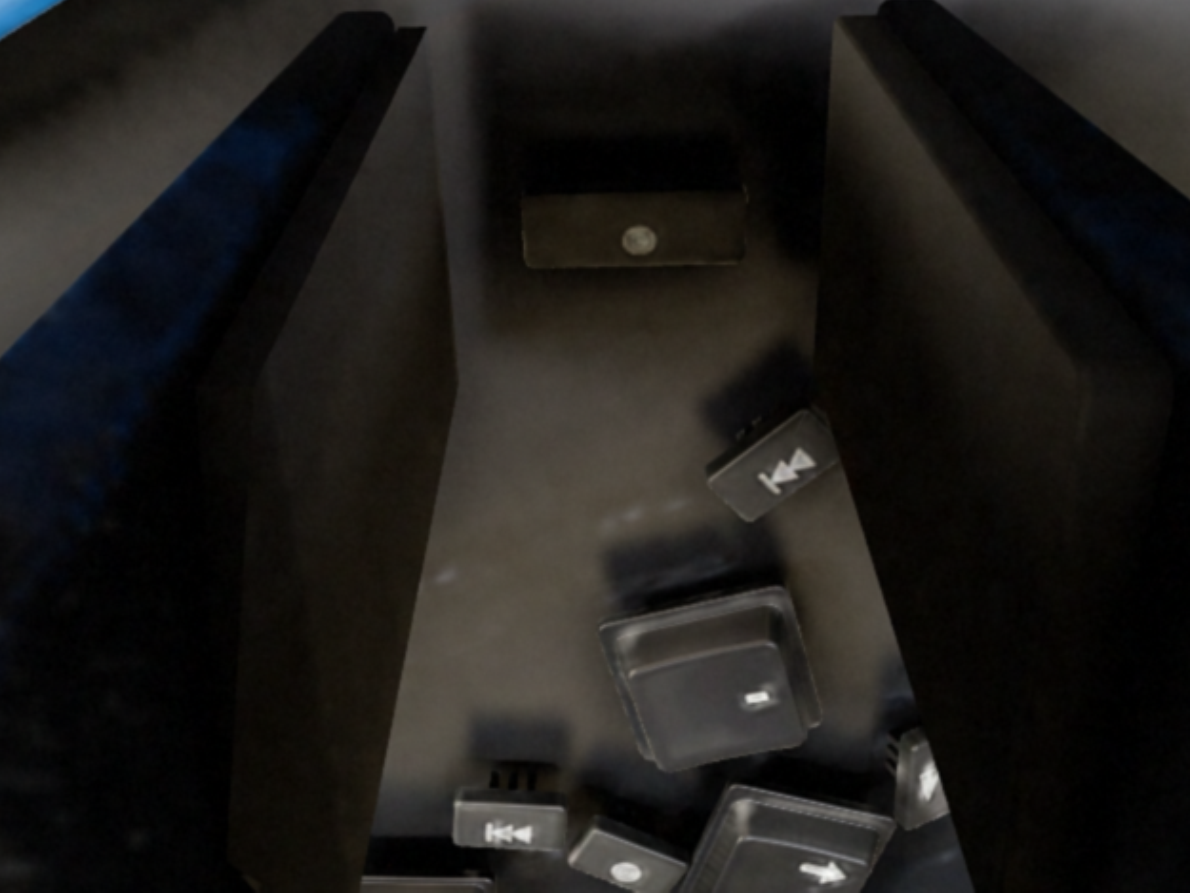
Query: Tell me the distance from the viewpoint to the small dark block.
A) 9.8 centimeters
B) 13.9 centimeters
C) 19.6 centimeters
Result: A
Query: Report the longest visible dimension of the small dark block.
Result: 1.7 centimeters
